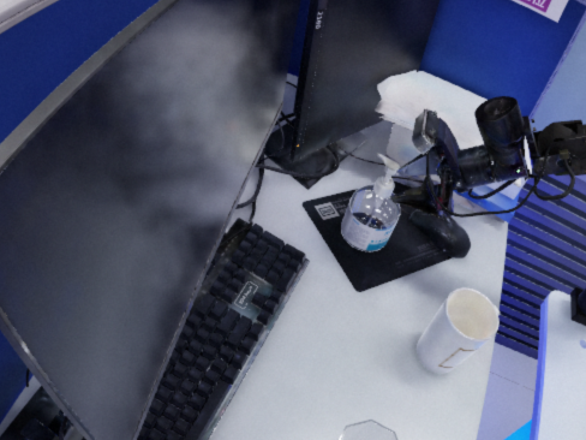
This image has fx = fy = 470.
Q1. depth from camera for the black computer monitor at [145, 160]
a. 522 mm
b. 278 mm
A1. b.

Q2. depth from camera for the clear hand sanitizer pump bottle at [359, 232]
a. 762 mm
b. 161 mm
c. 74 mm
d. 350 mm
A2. a.

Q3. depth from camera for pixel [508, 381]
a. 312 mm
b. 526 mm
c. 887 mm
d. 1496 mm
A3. d.

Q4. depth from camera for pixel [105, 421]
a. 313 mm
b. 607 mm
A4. a.

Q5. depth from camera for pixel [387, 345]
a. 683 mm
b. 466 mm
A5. a.

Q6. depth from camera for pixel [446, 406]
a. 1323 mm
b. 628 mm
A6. b.

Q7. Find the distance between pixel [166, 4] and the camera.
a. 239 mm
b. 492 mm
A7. a.

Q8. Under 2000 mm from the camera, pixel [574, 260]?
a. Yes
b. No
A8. a.

